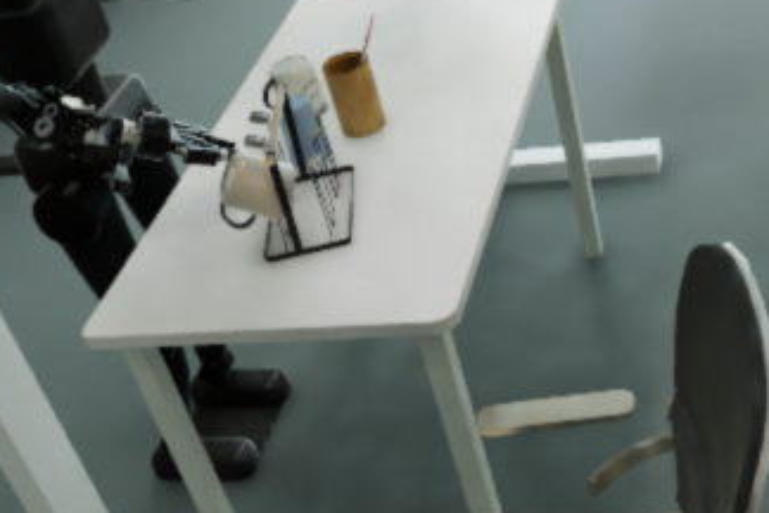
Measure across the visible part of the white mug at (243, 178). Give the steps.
Actual size: about 11.3 cm
Opposite edges: (237, 152), (254, 220)
Size in the image = sqrt((254 - 237)^2 + (220 - 152)^2) = 70 px
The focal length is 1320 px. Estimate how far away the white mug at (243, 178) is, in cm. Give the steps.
Distance from the camera = focal length * actual size / size in the image = 1320 * 11.3 / 70 = 213.1 cm
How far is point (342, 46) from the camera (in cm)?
266.5
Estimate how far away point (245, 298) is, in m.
2.021
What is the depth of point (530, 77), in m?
2.388
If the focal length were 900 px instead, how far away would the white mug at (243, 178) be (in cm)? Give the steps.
Distance from the camera = focal length * actual size / size in the image = 900 * 11.3 / 70 = 145.3 cm
